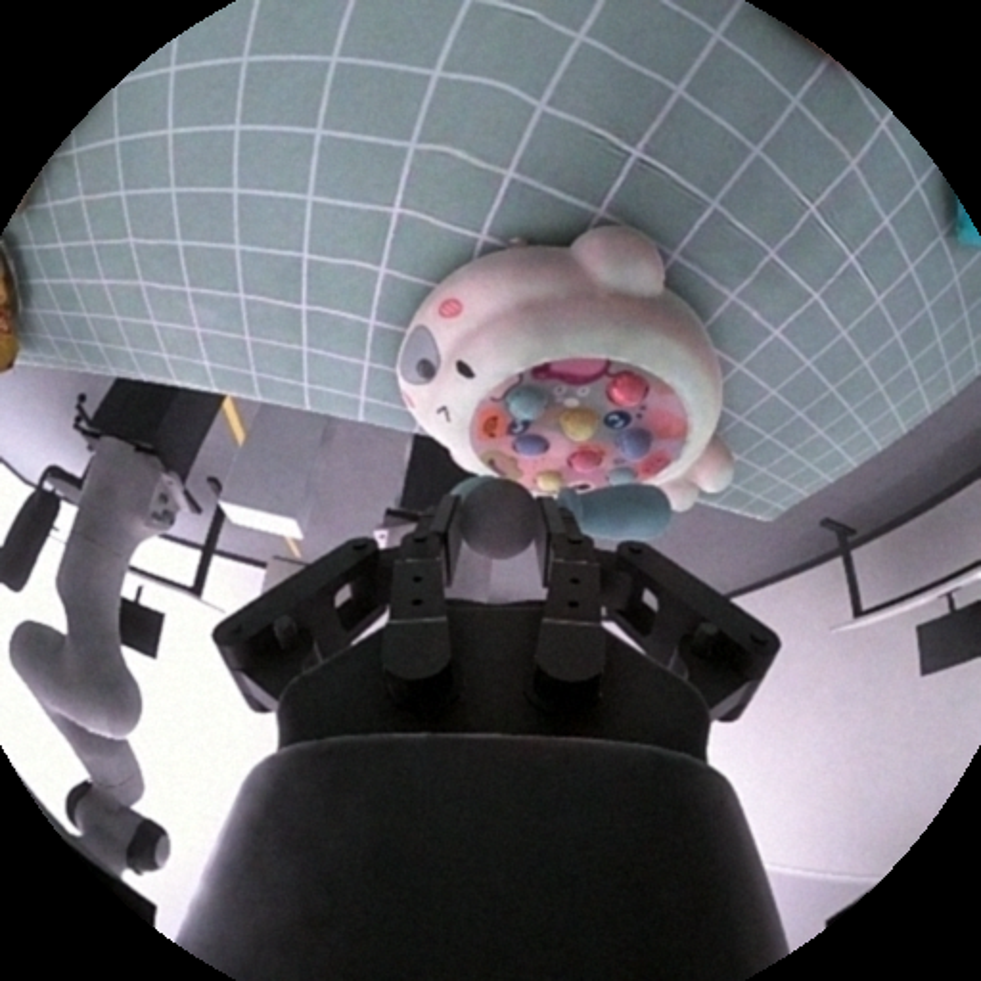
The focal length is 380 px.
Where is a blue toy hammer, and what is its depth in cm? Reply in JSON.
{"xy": [512, 522], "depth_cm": 15.0}
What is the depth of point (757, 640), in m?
0.065
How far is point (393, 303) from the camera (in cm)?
20.4
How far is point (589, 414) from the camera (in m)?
0.206
